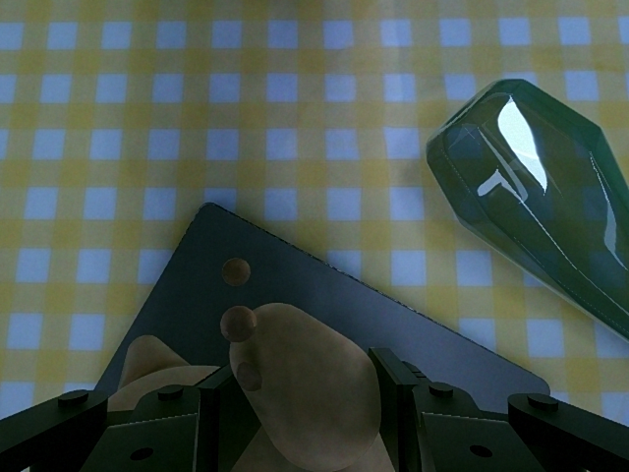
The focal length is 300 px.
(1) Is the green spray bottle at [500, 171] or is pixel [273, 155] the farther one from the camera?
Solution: pixel [273, 155]
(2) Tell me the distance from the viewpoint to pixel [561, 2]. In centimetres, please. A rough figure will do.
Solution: ~28 cm
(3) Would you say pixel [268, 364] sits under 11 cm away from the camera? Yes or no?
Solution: yes
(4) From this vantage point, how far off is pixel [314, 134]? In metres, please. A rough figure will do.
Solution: ~0.27 m
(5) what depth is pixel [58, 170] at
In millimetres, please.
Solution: ~270 mm
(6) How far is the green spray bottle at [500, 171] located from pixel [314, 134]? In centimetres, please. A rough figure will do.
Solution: ~15 cm
